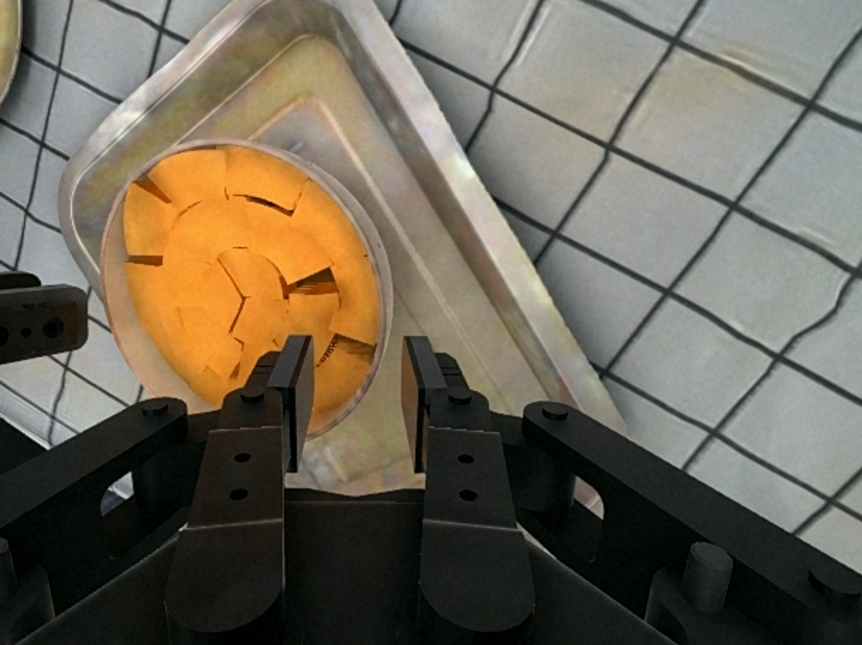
what in-plane offset gets the end effector aligned with pixel (667, 16) in the wrist cam view
[A] right by 10 cm, then down by 10 cm
[B] left by 10 cm, then up by 10 cm
[C] right by 10 cm, then up by 10 cm
[D] left by 10 cm, then down by 10 cm
Answer: [C] right by 10 cm, then up by 10 cm
distance left right from fingers to pixel (840, 52)?
[A] left by 15 cm
[B] right by 15 cm
Answer: [B] right by 15 cm
wrist camera: gripper needs up or down to point at pixel (840, 52)?
[A] up
[B] down
Answer: [A] up
